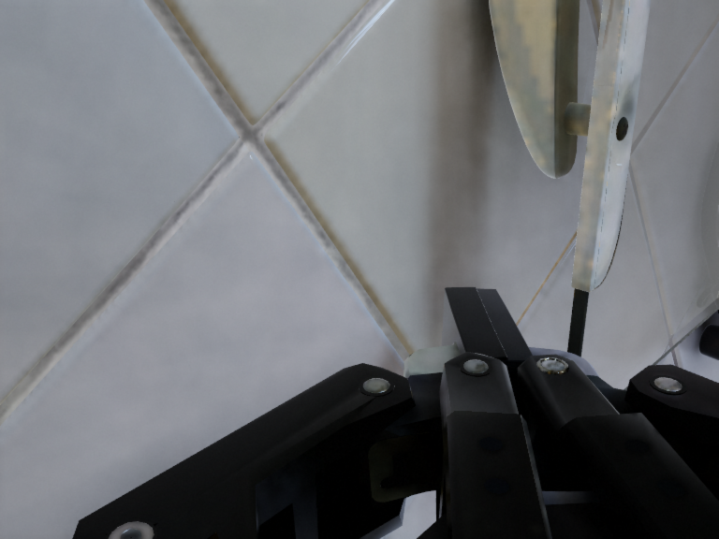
please estimate depth for the spot at <714, 531>
82 millimeters

From this vantage point, how far off is the spot at <450, 531>?
85 millimeters

Estimate the camera's range to the spot at <477, 109>.
180 millimeters

Between the spot at <296, 188> and the spot at <26, 477>, which is further from where the shot was taken?
the spot at <296, 188>

How much distance separates the camera from the spot at <247, 160>?
136 millimeters

Checking: how far is the spot at <249, 51> from my camera right now?
130 millimeters

The spot at <296, 188> to the spot at <714, 531>, how far?
95 millimeters

How far do you reckon the spot at <249, 51> is from the spot at <450, 531>?
88 millimeters

